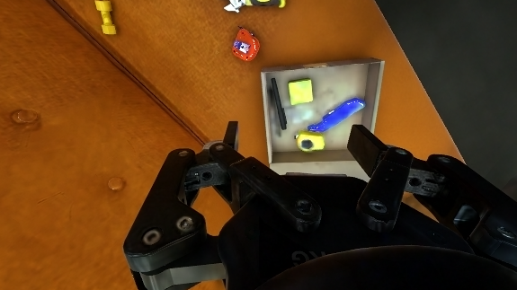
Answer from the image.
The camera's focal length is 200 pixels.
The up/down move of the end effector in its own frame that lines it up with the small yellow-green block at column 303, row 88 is 0.047 m down.
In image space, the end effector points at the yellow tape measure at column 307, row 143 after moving down.
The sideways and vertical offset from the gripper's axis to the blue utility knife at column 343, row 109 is 0.182 m to the right and 0.095 m down.
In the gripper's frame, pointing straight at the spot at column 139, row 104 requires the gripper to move down.
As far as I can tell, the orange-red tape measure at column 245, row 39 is 0.425 m from the camera.
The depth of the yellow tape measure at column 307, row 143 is 0.521 m.
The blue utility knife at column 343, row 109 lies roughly 0.365 m from the fingertips.
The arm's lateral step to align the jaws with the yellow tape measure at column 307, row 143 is 0.106 m to the right.
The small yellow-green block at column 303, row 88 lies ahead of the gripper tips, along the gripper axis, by 0.308 m.
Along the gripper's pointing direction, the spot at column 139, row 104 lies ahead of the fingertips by 0.294 m.
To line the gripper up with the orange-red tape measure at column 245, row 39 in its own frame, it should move 0.050 m to the left and 0.057 m up.
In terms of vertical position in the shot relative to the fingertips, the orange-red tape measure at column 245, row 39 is further up.
